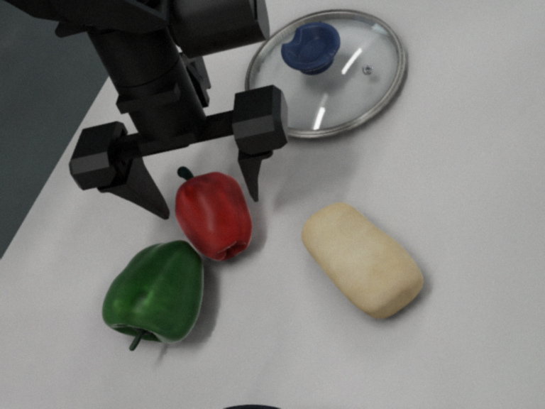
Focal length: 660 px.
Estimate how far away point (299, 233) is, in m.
0.61
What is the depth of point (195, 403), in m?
0.56
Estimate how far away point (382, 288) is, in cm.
51.7
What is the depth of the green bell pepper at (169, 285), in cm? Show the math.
True span ≈ 9.6 cm
Edges: (121, 332), (200, 257)
Span in the image = sqrt((200 - 121)^2 + (332 - 257)^2) = 109 px
Depth = focal length * true span / span in the image = 660 * 9.6 / 109 = 58.1 cm
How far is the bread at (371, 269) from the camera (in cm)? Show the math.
True span ≈ 10.9 cm
Edges: (315, 213), (406, 304)
Span in the image = sqrt((406 - 315)^2 + (304 - 213)^2) = 129 px
Depth = focal length * true span / span in the image = 660 * 10.9 / 129 = 55.8 cm
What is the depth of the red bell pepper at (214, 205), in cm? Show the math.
True span ≈ 7.9 cm
Edges: (210, 258), (217, 171)
Span in the image = sqrt((217 - 210)^2 + (258 - 171)^2) = 87 px
Depth = focal length * true span / span in the image = 660 * 7.9 / 87 = 59.9 cm
